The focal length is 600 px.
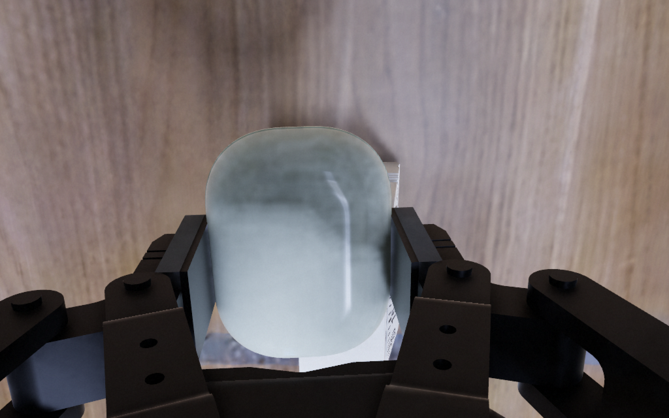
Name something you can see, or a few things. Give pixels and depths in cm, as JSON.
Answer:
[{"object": "small white case", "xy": [278, 221], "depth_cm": 13.7}]

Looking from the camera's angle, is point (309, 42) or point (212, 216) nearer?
point (212, 216)

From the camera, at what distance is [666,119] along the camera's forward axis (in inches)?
10.91

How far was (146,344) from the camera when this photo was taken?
0.087 meters

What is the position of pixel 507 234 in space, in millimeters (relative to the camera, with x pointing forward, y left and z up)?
(295, -85, -12)

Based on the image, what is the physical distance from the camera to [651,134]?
0.280 meters

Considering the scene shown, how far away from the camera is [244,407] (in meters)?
0.081

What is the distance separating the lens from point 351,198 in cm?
13.7

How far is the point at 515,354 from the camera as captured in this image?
0.113 m

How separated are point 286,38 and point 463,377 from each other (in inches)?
8.19

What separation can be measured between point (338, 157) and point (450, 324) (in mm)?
57

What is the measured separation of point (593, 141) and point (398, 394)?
24.5 cm

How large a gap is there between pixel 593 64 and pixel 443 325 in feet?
0.721

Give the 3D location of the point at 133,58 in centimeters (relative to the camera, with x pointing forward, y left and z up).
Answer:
(25.8, 8.7, 6.5)

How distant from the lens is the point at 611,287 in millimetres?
308

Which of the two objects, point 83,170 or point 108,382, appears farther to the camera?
point 83,170

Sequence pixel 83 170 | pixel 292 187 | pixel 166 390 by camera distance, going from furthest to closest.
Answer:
pixel 83 170 → pixel 292 187 → pixel 166 390

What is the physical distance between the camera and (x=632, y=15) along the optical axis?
10.22 inches
